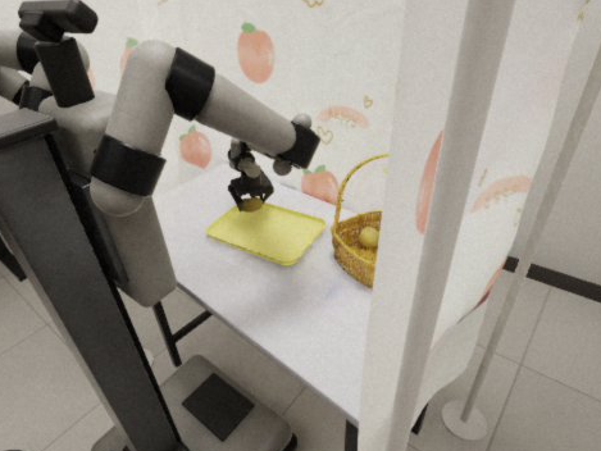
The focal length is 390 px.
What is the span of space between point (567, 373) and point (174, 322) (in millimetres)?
1608

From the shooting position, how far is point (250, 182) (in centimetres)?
103.7

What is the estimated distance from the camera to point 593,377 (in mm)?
1552

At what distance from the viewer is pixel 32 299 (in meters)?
1.936

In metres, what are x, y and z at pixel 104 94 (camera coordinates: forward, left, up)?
(0.620, 0.330, 0.220)

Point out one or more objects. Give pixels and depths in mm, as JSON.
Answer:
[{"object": "yellow tray", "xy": [299, 231], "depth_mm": 1098}, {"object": "yellow wicker handbasket", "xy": [354, 263], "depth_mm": 901}]

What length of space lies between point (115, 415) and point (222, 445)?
17.01 inches

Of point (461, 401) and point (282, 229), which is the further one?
point (461, 401)

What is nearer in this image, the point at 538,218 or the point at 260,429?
the point at 538,218

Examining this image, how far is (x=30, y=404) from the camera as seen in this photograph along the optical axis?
4.764 ft

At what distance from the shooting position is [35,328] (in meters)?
1.770

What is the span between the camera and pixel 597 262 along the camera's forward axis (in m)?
1.785

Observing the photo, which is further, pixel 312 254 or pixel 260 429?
pixel 260 429

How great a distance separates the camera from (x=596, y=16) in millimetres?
1403

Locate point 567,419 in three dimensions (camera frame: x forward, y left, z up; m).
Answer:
(1.420, -0.896, -0.661)

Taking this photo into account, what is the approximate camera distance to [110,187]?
20.39 inches

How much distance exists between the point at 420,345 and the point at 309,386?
15.88 inches

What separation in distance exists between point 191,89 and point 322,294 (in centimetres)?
54.7
